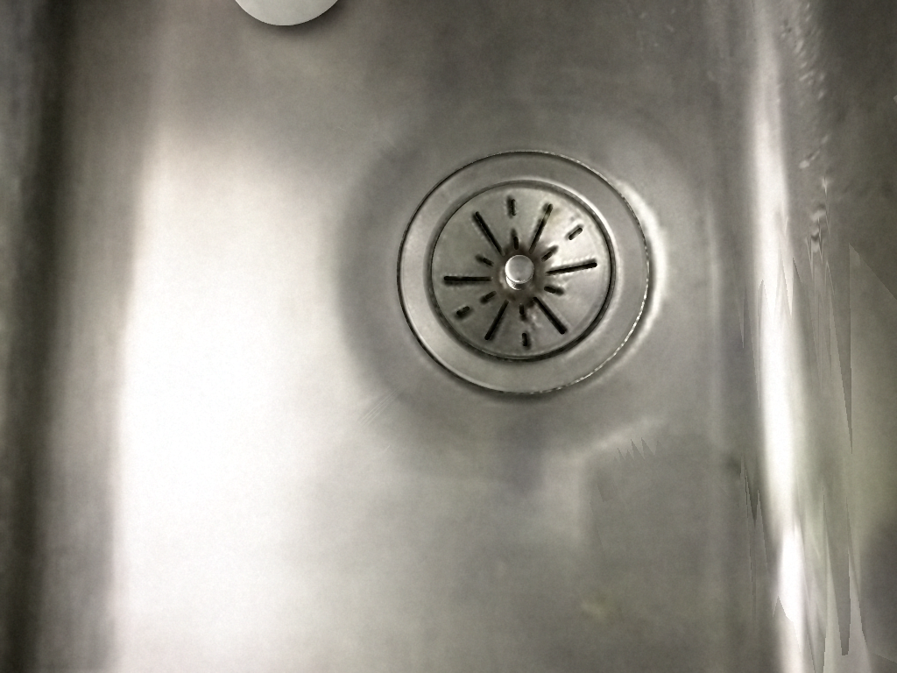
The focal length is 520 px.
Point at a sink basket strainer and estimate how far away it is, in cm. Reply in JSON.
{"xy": [493, 247], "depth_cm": 25.6}
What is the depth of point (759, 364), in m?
0.212
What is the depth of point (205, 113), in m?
0.262
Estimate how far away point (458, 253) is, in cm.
25.2
